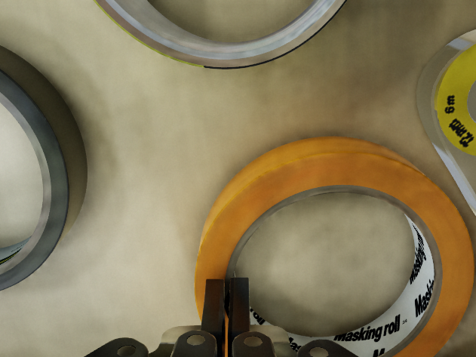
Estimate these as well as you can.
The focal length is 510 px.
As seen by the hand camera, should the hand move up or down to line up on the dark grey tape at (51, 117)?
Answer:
Direction: up.
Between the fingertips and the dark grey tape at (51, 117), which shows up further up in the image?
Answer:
In the image, the dark grey tape at (51, 117) appears further up.
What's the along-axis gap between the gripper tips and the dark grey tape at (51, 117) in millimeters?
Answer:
The dark grey tape at (51, 117): 7 mm.
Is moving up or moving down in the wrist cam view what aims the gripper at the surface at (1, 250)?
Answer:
Needs to go up.
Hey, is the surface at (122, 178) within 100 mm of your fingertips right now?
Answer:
Yes
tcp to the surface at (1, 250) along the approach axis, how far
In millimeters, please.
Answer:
23 mm more.
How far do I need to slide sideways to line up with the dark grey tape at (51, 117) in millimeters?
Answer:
59 mm left.
